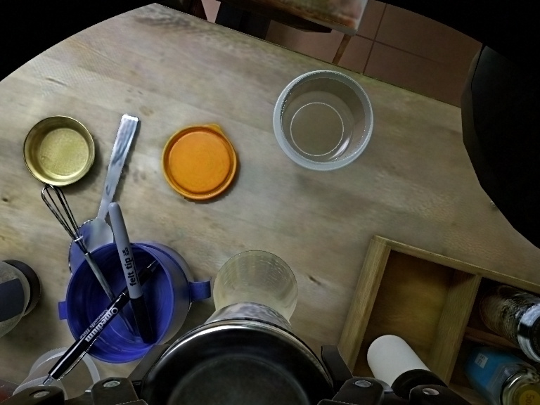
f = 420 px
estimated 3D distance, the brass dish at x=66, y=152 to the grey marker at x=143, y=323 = 20.3 cm.
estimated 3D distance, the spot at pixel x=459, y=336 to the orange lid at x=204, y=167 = 30.8 cm.
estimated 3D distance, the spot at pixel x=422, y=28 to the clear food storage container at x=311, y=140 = 112.4 cm.
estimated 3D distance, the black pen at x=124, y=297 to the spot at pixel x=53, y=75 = 25.3 cm.
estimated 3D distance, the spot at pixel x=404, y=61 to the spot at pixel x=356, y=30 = 94.7 cm.
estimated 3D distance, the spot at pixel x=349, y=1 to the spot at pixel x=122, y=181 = 34.0 cm.
